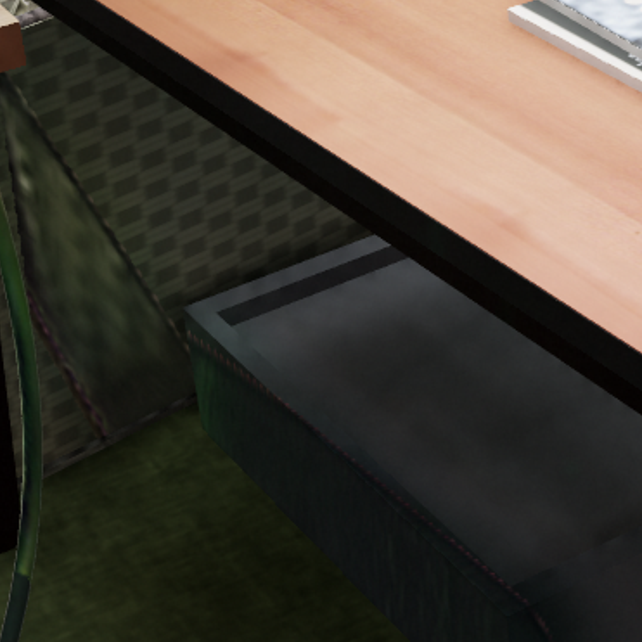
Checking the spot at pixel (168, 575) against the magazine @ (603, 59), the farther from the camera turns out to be the spot at pixel (168, 575).
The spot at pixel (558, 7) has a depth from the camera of 1.0 m.
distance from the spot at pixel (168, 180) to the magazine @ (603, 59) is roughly 0.6 m
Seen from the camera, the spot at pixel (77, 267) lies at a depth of 1.5 m.
